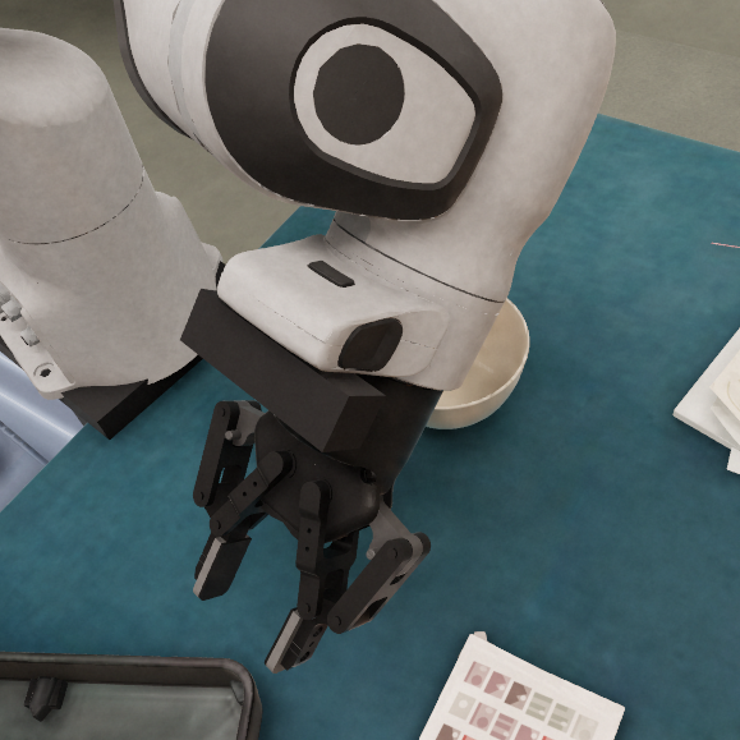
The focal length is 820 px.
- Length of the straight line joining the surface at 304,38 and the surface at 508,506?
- 376mm
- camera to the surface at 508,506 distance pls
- 562mm
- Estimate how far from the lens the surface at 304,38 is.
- 265mm
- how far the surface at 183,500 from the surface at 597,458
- 297mm
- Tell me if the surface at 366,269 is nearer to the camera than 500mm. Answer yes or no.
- Yes
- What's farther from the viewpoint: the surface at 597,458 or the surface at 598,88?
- The surface at 597,458
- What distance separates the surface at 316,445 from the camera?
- 317mm
